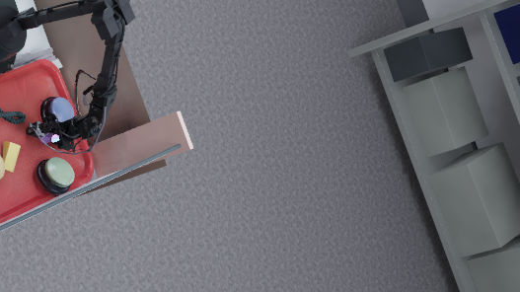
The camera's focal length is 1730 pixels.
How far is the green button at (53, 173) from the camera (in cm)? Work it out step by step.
Actual span ~ 8.8 cm
Opposite edges: (41, 161), (68, 188)
Span in pixels = sqrt((68 - 41)**2 + (188 - 161)**2) = 38 px
Depth = focal length * actual span / span in pixels = 1730 * 8.8 / 38 = 400.6 cm
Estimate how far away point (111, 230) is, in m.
5.094
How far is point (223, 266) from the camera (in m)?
5.416
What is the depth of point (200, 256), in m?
5.351
